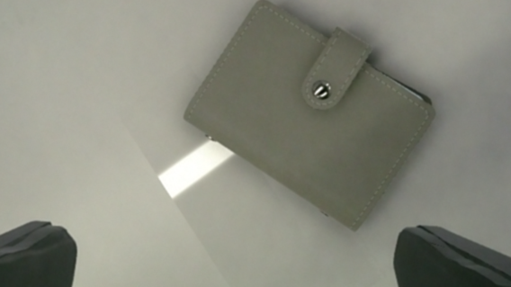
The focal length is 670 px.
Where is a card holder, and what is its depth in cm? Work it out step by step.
Pixel: (335, 104)
Edges: (224, 49), (401, 166)
Size in the image = √((401 - 224)² + (166 - 49)²) = 212 px
True size ≈ 10.6 cm
Distance from the camera = focal length · true size / size in the image = 670 · 10.6 / 212 = 33.5 cm
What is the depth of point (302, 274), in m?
0.35
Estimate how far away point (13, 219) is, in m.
0.38
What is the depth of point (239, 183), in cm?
36.2
